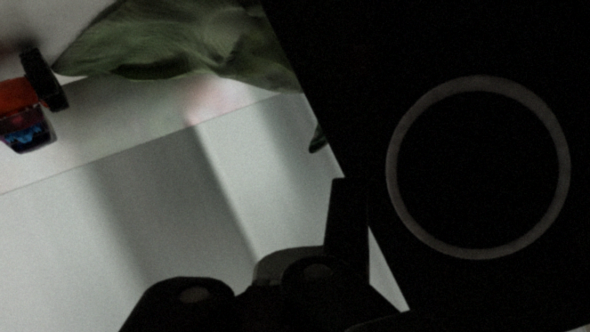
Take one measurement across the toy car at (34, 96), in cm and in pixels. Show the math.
Actual span ≈ 5.9 cm
Edge pixels: (34, 46), (34, 151)
Span in pixels = 151 − 46 = 105 px
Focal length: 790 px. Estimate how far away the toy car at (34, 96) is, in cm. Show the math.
Depth = focal length × actual span ÷ span in pixels = 790 × 5.9 ÷ 105 = 44.4 cm
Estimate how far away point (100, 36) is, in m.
0.45
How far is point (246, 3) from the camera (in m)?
0.43
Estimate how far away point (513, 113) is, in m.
0.18
